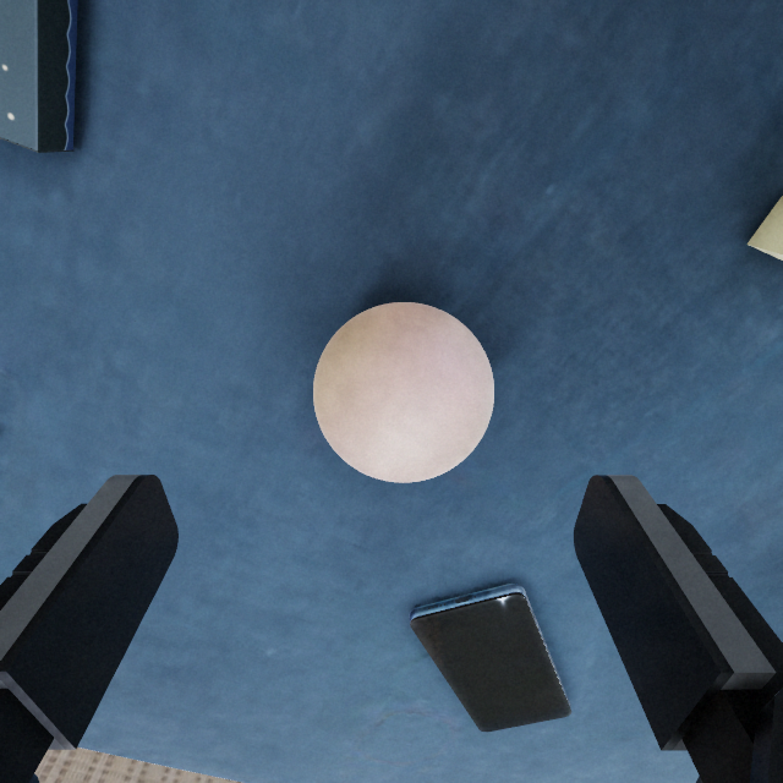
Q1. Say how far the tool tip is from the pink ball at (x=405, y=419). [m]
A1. Around 0.033 meters, I'd say.

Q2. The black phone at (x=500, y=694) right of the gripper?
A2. yes

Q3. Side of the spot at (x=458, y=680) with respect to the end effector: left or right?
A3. I'd say right.

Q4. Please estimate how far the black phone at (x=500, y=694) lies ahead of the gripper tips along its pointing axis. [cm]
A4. It's 8.2 centimeters.

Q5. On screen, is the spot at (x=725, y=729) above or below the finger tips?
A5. The spot at (x=725, y=729) appears below the finger tips in the picture.

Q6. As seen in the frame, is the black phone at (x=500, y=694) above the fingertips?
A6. No.

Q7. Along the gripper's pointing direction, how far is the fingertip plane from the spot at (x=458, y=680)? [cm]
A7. Around 8.2 centimeters to go.

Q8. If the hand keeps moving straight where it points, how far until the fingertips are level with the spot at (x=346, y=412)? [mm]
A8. About 37 millimeters, forward only.

